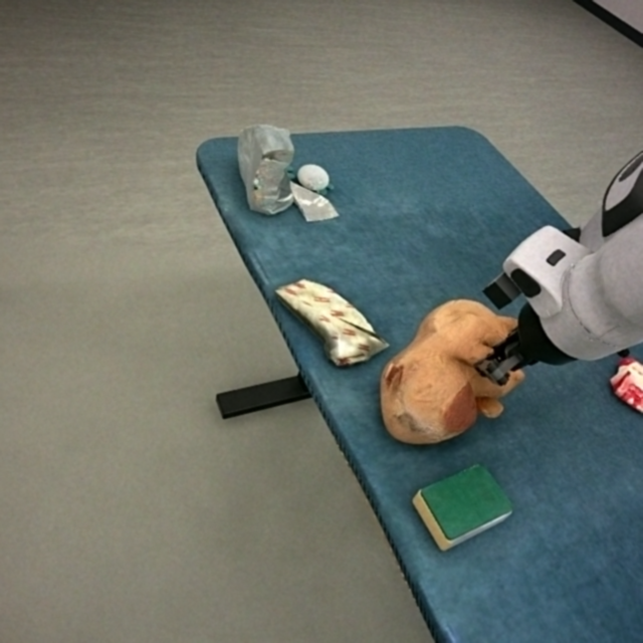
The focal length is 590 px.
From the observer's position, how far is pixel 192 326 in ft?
5.872

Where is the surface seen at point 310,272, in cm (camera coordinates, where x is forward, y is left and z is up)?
(96.2, 1.7, 7.9)

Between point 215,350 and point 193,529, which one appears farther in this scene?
point 215,350

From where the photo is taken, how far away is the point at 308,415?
167.0cm

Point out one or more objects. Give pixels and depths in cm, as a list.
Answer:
- translucent plastic bag (266, 153): 93.6 cm
- cream wrapped packet (347, 350): 85.0 cm

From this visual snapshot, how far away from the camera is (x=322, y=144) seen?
1232 mm

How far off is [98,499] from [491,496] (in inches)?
39.60

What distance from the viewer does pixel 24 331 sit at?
1.644 metres

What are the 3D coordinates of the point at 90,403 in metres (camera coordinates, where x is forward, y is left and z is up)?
(1.542, 0.603, -0.214)

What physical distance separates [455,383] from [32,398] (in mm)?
1223

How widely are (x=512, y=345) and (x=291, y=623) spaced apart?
96.9cm

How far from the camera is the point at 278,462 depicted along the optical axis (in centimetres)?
155.1

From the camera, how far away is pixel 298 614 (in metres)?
1.314

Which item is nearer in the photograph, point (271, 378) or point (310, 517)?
point (310, 517)

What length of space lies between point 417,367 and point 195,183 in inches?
68.73

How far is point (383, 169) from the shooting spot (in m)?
1.221

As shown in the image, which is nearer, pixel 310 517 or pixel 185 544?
pixel 185 544

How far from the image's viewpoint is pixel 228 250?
2047 mm
